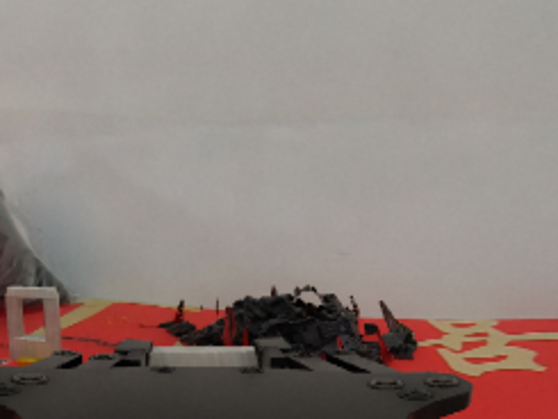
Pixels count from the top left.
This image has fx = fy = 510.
Prompt: Work out how far the surface at (183, 379) is from the surface at (244, 322). [m]
Response: The distance from the surface at (183, 379) to the surface at (244, 322) is 0.432 metres.

Prompt: Estimate the camera's range to the surface at (146, 406). [m]
Response: The distance from the camera to the surface at (146, 406) is 0.067 metres.

Prompt: which one closer to camera, the surface at (162, 417) or the surface at (244, 322)?
Response: In the depth comparison of the surface at (162, 417) and the surface at (244, 322), the closer one is the surface at (162, 417).

Prompt: Is the surface at (215, 340) nearer the camera than the surface at (28, 395), or is it the reverse?
Response: Weighing the surface at (215, 340) against the surface at (28, 395) for camera distance, the nearer is the surface at (28, 395).

Prompt: How far is the surface at (183, 379) from where the picture was taken? [m]
Response: Measured from the camera, the surface at (183, 379) is 0.083 metres away.

Prompt: Give the depth of the surface at (317, 331) relative to the camera. [m]
Response: Measured from the camera, the surface at (317, 331) is 0.471 metres away.

